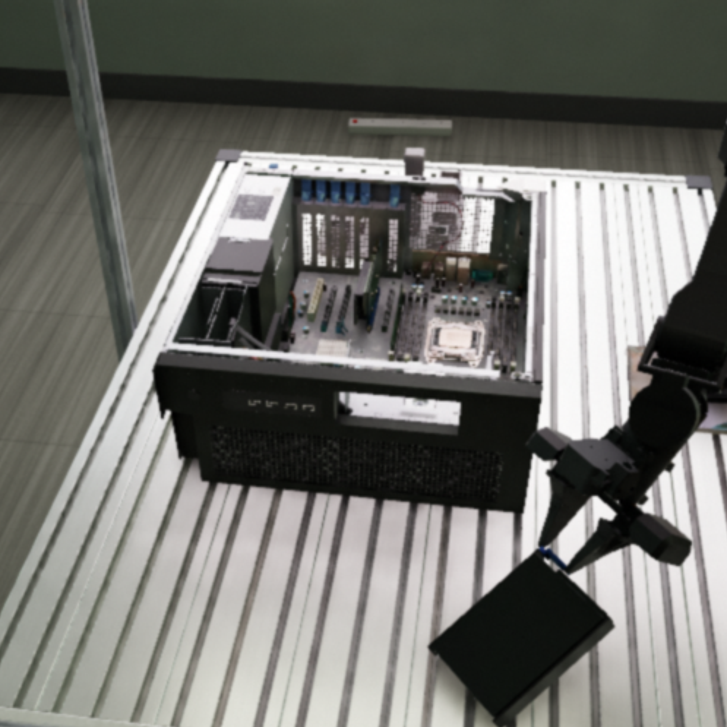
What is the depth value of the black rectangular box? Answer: 42.0 in
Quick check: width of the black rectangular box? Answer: 5.7 in
